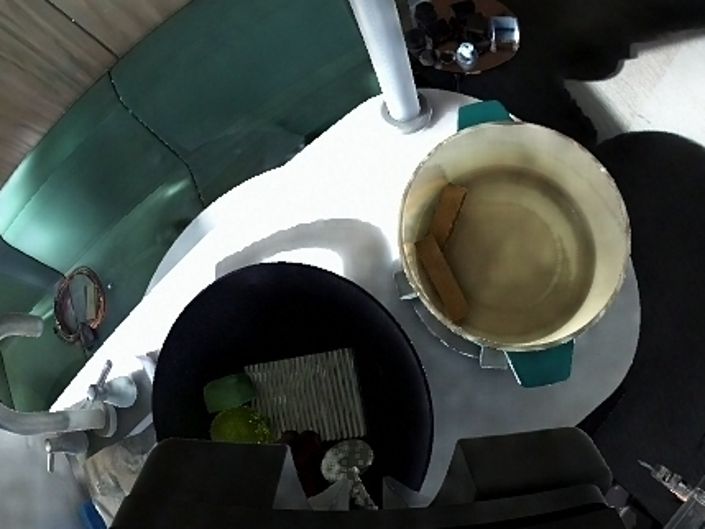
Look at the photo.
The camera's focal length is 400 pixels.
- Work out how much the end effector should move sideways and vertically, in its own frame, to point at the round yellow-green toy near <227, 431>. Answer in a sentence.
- Go 8.3 centimetres left and 4.2 centimetres down.
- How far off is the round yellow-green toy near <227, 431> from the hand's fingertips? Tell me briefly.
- About 11.8 centimetres.
